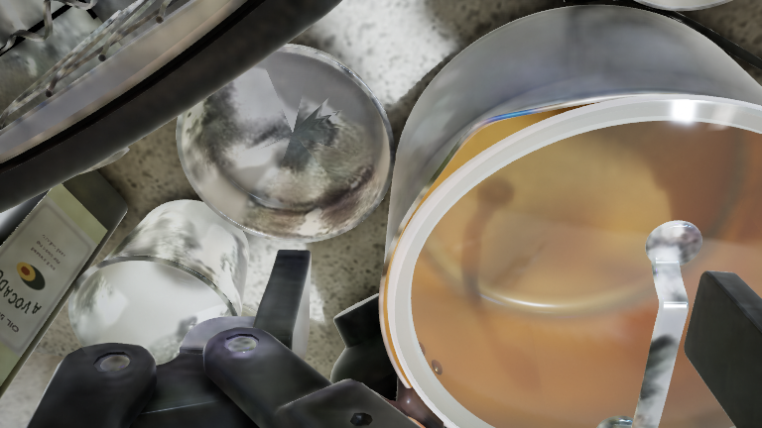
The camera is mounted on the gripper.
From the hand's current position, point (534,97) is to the right.
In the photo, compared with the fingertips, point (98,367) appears lower.
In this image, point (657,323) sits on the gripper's right.
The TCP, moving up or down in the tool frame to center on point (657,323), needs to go 66 millimeters down.
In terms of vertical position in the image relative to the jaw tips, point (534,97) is further up.
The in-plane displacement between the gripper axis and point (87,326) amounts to 205 millimeters to the left and 147 millimeters down.
